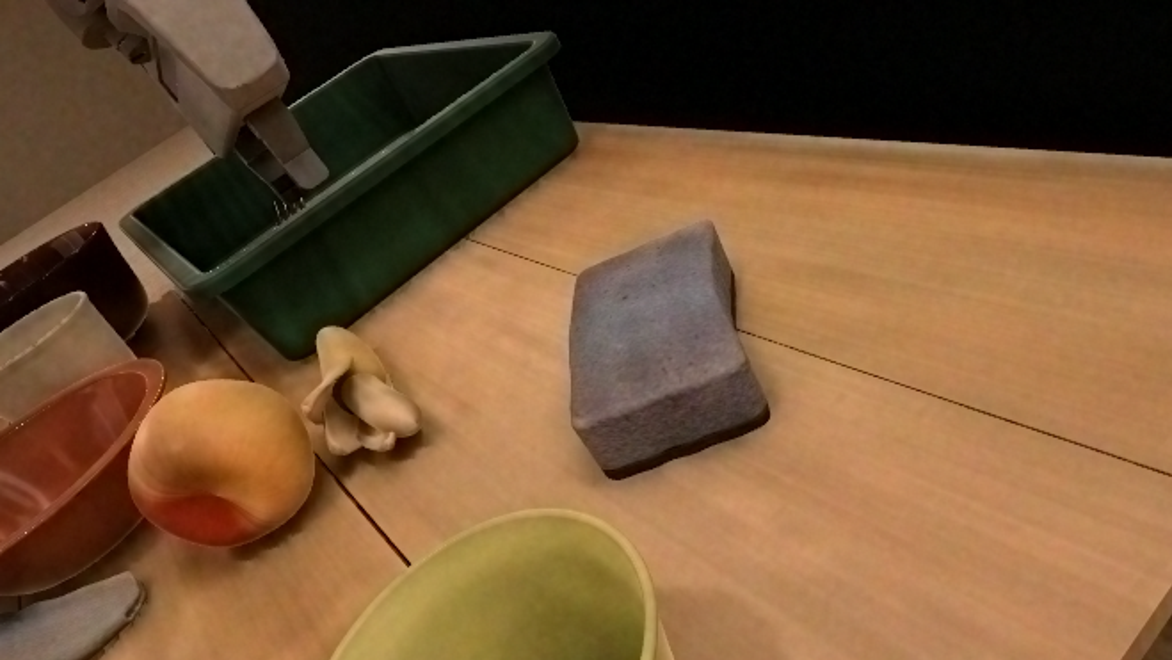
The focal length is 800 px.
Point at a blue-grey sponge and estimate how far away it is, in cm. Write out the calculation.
Pixel: (626, 410)
Edge pixels: (570, 384), (736, 323)
Apparent span = √((736 − 570)² + (384 − 323)²) = 177 px
Actual span ≈ 6.4 cm
Depth = focal length × actual span ÷ apparent span = 800 × 6.4 ÷ 177 = 28.9 cm
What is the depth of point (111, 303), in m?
0.61
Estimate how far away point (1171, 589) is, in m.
0.19
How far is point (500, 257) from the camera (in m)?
0.47
